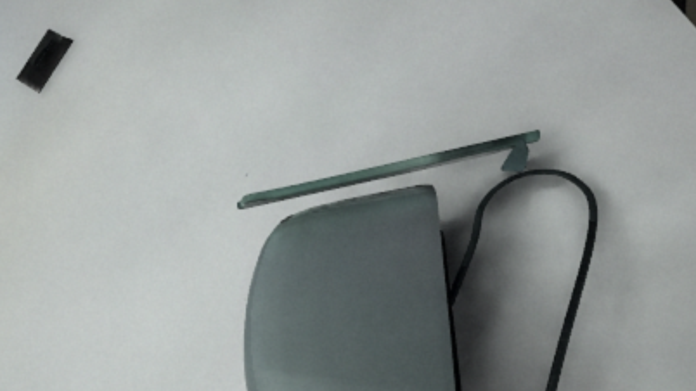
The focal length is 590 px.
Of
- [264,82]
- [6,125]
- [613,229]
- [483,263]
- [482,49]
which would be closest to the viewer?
[613,229]

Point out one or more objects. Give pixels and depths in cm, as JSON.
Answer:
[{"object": "small black plate", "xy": [40, 75], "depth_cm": 71.9}, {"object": "grey curved shell", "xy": [324, 303], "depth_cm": 26.5}]

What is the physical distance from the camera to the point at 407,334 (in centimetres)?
25.9

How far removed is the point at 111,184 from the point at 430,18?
333 millimetres

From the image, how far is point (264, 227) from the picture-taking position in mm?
448

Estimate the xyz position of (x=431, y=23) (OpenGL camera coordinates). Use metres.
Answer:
(0.062, 0.128, -0.453)

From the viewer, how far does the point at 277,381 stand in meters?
0.241

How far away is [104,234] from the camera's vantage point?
0.536m

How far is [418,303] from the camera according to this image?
270 mm

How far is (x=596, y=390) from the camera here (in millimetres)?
300

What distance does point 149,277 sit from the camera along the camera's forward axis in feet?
1.589

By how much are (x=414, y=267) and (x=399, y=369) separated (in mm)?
55

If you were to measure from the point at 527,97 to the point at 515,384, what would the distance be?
179 millimetres

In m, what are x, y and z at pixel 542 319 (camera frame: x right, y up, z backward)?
(0.105, -0.068, -0.326)

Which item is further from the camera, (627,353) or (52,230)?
(52,230)

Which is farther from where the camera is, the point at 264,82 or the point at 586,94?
the point at 264,82

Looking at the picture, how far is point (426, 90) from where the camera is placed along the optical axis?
42.9 cm

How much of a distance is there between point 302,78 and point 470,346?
0.868ft
